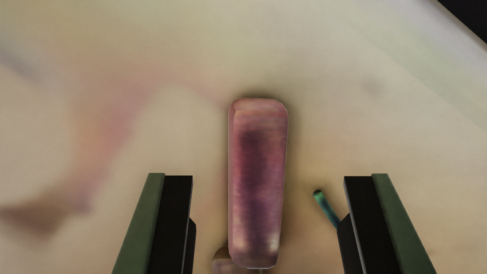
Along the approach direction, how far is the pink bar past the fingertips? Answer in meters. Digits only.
0.020
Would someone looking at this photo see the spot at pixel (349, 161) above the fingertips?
yes
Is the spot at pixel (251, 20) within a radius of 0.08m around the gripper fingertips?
yes
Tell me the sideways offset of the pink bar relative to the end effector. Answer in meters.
0.002 to the left
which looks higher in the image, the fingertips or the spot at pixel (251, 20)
the spot at pixel (251, 20)
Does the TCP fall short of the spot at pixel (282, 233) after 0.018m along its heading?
yes
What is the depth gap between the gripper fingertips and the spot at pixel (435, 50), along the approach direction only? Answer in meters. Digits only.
0.030
